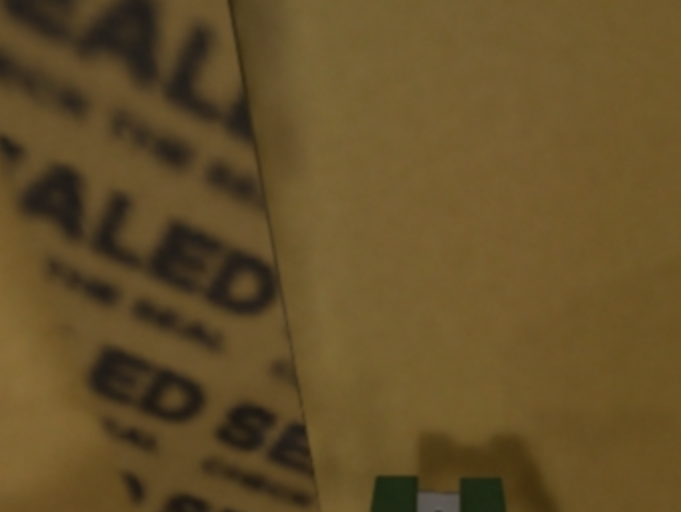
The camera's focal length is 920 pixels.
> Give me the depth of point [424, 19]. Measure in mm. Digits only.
89
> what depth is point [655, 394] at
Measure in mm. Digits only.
115
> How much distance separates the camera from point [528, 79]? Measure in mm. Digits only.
92
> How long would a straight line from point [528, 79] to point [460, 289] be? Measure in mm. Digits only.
27
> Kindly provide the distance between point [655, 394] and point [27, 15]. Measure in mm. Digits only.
84
